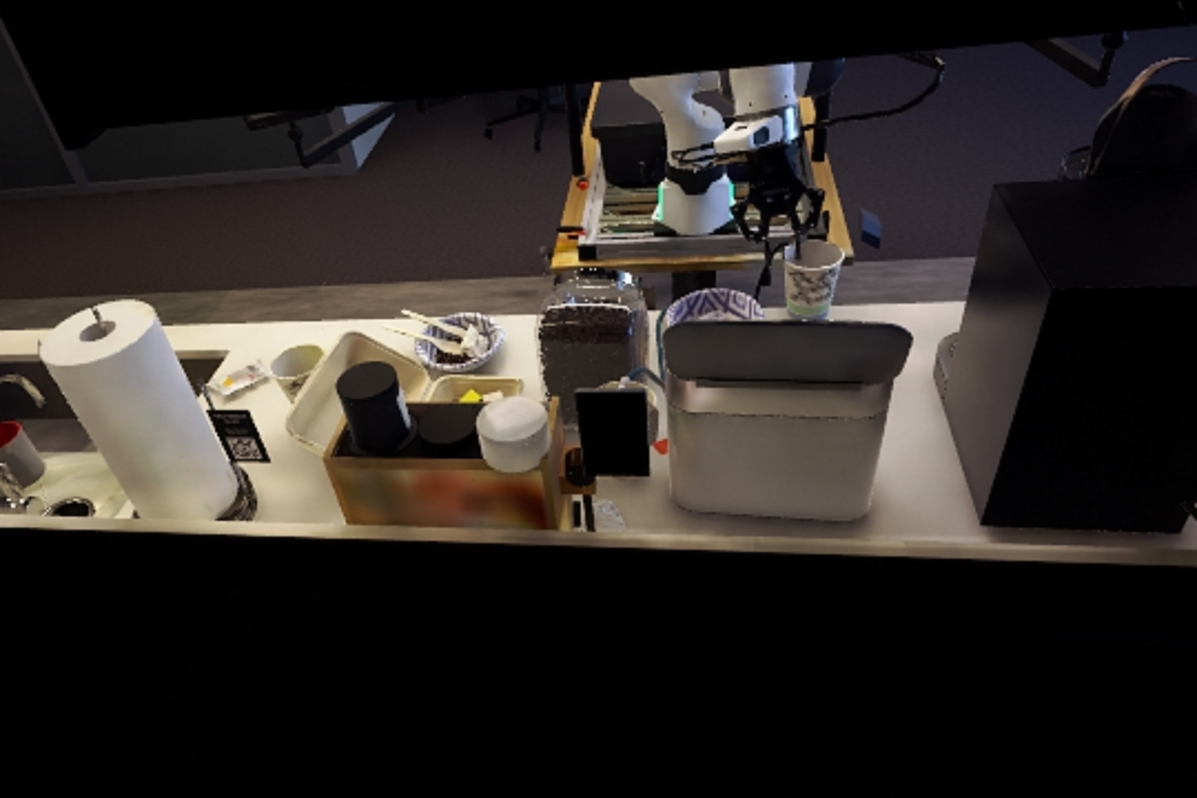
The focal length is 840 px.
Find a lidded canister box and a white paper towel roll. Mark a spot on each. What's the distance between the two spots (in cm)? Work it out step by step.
Lidded canister box: at (756, 433), depth ≈ 96.5 cm
White paper towel roll: at (134, 360), depth ≈ 97.5 cm
Difference across the image ≈ 72.4 cm
Depth difference = 97.5 - 96.5 = 1.0 cm
Total distance = √(difference across the image² + depth difference²) = √(72.4² + 1.0²) = 72.4 cm
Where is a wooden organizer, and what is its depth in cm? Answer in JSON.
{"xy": [539, 502], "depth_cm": 94.0}
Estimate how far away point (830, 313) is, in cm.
135.6
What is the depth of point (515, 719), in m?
1.31
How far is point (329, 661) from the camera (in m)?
1.30
